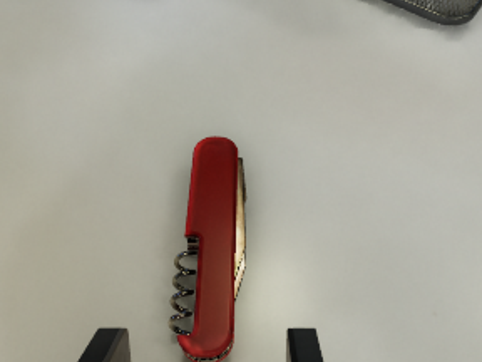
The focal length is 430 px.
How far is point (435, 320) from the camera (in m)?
0.162
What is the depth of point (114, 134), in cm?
20.5
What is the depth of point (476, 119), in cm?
21.6
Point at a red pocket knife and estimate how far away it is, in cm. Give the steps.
Location: (213, 163)
Endpoints: (194, 361), (229, 139)
Size in pixels = √((229 - 194)² + (361 - 139)²) = 225 px
Physical size ≈ 8.9 cm
Distance from the camera = focal length × physical size / size in pixels = 430 × 8.9 / 225 = 17.0 cm
